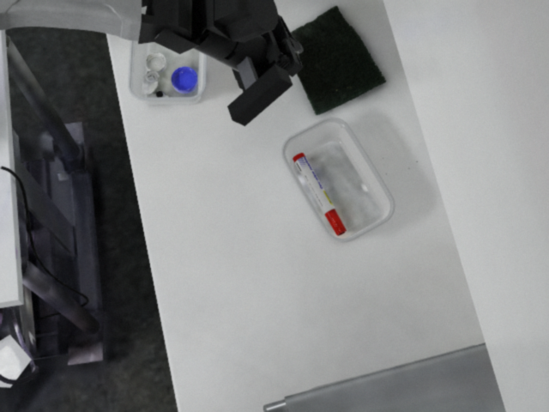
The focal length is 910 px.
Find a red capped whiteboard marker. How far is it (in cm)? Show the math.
Position in the image: (317, 190)
Edges: (297, 154), (329, 211)
Size in pixels = sqrt((329 - 297)^2 + (211 - 154)^2) = 65 px
Physical size ≈ 9.7 cm
Distance from the camera = focal length * physical size / size in pixels = 910 * 9.7 / 65 = 135.8 cm
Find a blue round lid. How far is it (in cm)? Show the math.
Position in the image: (181, 78)
Edges: (171, 80), (198, 80)
Size in pixels = 198 - 171 = 27 px
Physical size ≈ 4.1 cm
Distance from the camera = focal length * physical size / size in pixels = 910 * 4.1 / 27 = 138.2 cm
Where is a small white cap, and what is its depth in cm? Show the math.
Position in the image: (154, 63)
Edges: (145, 63), (166, 63)
Size in pixels = 166 - 145 = 21 px
Physical size ≈ 3.3 cm
Distance from the camera = focal length * physical size / size in pixels = 910 * 3.3 / 21 = 143.0 cm
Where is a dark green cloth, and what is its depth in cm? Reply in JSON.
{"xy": [326, 75], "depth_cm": 137.1}
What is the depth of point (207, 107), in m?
1.381
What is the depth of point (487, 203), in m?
0.542
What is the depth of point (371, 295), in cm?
128.8
